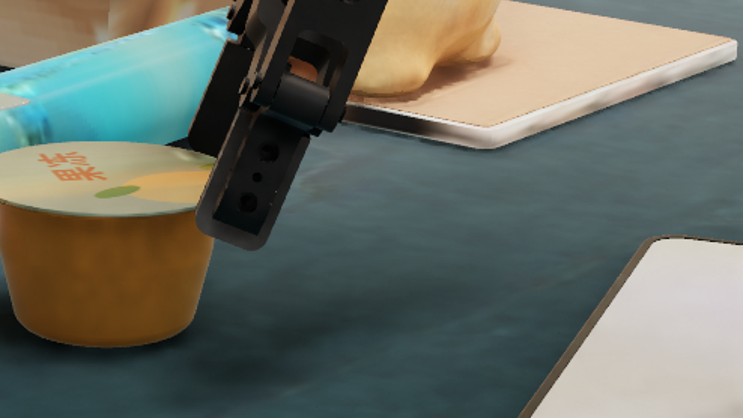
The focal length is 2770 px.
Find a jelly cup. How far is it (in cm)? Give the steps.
Pixel: (118, 302)
Edges: (4, 271), (204, 281)
Size in pixels = √((204 - 4)² + (281 - 271)²) = 200 px
True size ≈ 6.0 cm
Depth = focal length · true size / size in pixels = 2770 · 6.0 / 200 = 83.1 cm
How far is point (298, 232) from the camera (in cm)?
95.9
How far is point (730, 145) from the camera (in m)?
1.092
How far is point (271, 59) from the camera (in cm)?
76.2
